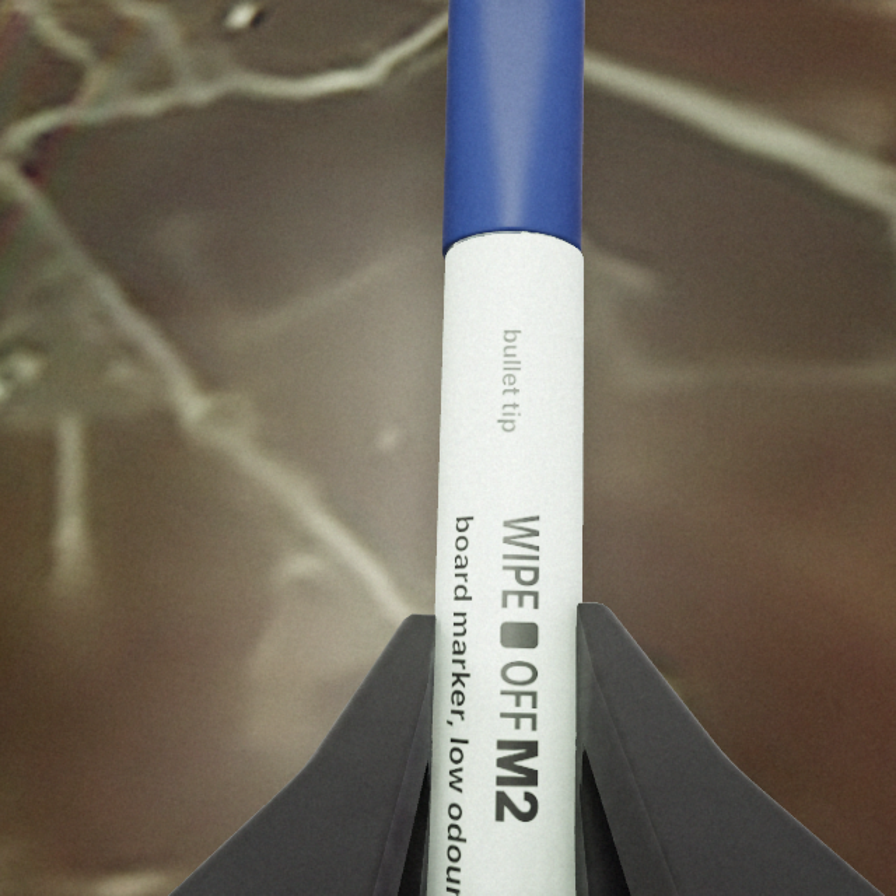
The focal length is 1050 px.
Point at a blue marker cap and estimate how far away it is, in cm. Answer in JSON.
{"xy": [490, 114], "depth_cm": 11.4}
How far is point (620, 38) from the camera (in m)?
0.182
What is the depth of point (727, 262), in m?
0.169
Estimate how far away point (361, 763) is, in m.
0.079
